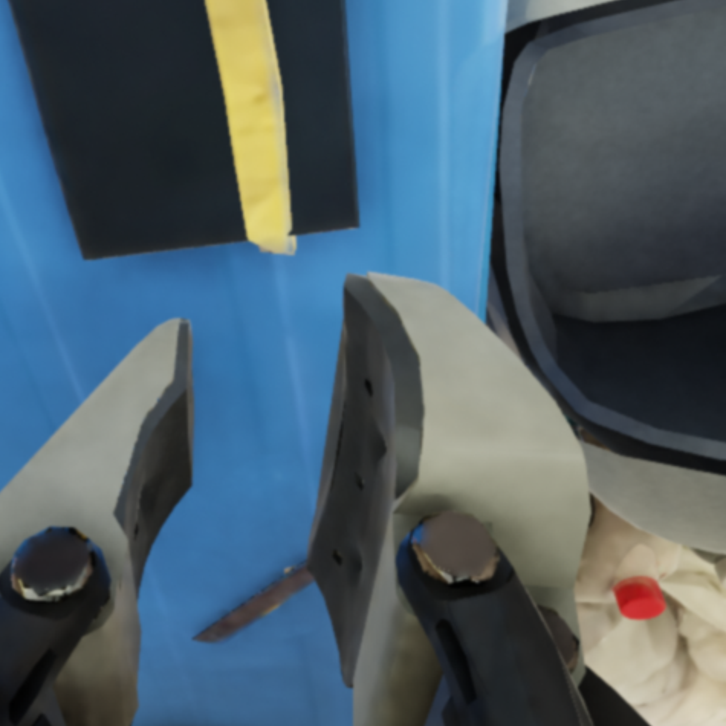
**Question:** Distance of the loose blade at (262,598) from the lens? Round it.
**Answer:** The range from the camera to the loose blade at (262,598) is 25 centimetres.

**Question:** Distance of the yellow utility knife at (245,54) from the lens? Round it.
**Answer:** The range from the camera to the yellow utility knife at (245,54) is 12 centimetres.

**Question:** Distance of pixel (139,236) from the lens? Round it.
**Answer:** The range from the camera to pixel (139,236) is 14 centimetres.

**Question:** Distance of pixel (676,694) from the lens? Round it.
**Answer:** The range from the camera to pixel (676,694) is 113 centimetres.

